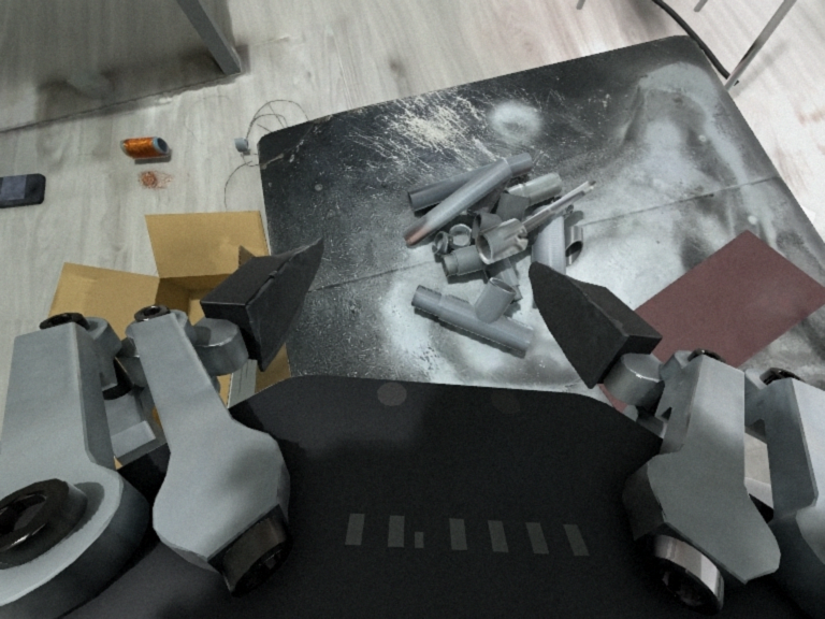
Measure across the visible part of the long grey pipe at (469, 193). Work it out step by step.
Physical size ≈ 12.3 cm
Opposite edges: (406, 242), (508, 164)
Apparent size = √((508 - 406)² + (242 - 164)²) = 128 px
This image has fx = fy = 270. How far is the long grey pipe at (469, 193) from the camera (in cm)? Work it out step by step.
Distance = focal length · physical size / apparent size = 270 · 12.3 / 128 = 25.9 cm
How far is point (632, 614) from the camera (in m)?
0.03
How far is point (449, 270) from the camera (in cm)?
27.1
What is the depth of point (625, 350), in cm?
7.1
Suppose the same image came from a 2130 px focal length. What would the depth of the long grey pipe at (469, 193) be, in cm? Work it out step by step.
Distance = focal length · physical size / apparent size = 2130 · 12.3 / 128 = 204.7 cm
